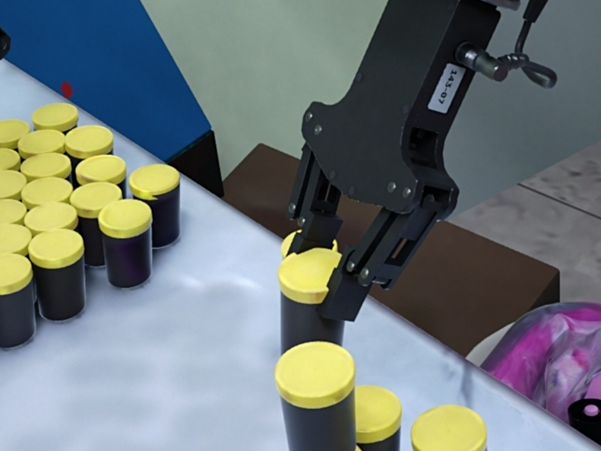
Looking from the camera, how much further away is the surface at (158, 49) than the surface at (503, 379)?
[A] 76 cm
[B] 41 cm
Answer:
[A] 76 cm
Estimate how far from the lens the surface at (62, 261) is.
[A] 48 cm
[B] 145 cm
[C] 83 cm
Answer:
[C] 83 cm
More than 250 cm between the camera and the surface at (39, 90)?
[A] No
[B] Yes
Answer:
[A] No
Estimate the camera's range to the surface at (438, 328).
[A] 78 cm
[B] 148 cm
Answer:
[B] 148 cm
